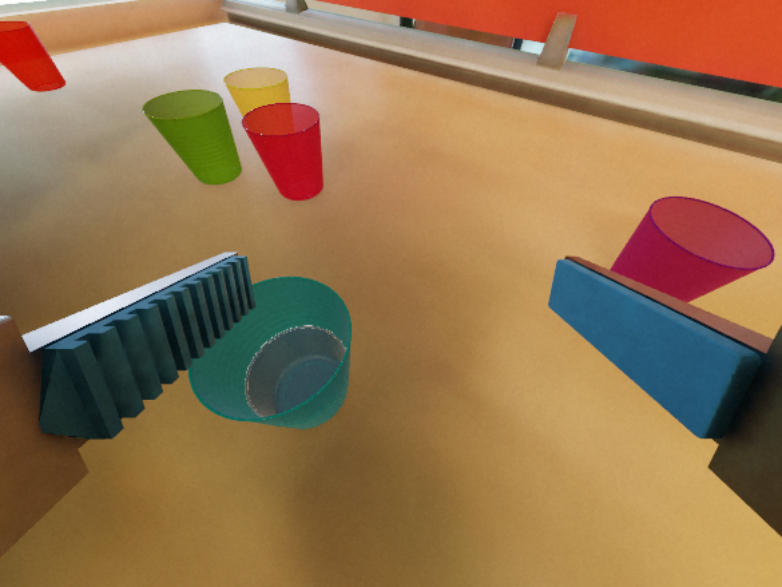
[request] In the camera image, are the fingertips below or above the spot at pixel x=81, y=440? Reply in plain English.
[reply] In the camera image, the fingertips are above the spot at pixel x=81, y=440.
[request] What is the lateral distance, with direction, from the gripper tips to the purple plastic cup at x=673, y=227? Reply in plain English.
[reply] 23.1 cm to the right.
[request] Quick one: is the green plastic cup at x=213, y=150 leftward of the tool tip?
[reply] yep
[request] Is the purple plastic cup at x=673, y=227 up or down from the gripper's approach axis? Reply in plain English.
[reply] It's down.
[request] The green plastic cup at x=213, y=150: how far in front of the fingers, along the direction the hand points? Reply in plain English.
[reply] That'd be 26.4 cm.
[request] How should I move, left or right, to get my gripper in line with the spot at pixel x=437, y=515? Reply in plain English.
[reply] From what I can see, right.
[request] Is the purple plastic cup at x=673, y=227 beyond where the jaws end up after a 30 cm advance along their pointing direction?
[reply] nope
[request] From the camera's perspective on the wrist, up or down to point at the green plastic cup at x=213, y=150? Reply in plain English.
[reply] Should be up.
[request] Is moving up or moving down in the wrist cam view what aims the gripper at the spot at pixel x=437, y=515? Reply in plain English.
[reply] Down, as the camera sees it.
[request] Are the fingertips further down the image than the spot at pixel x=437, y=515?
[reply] Nope.
